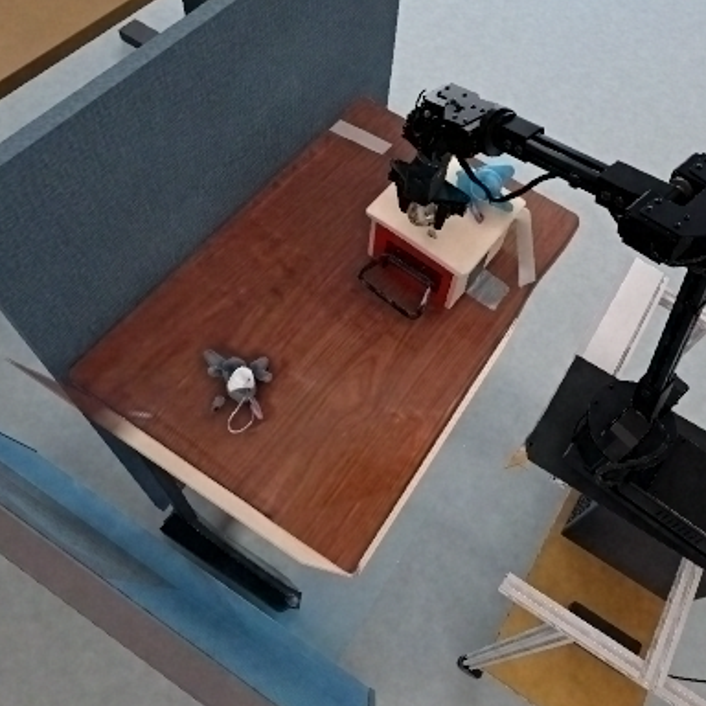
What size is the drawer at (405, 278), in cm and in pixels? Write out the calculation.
True size ≈ 11.3 cm
Edge pixels: (373, 257), (444, 305)
Size in pixels = √((444 - 373)² + (305 - 257)²) = 86 px
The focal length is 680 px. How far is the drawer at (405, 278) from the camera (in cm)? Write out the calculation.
Distance = focal length · true size / size in pixels = 680 · 11.3 / 86 = 89.3 cm
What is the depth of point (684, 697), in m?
0.732
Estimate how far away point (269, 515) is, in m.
0.737
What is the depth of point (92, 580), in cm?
60.7
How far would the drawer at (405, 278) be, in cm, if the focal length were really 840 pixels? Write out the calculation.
Distance = focal length · true size / size in pixels = 840 · 11.3 / 86 = 110.4 cm
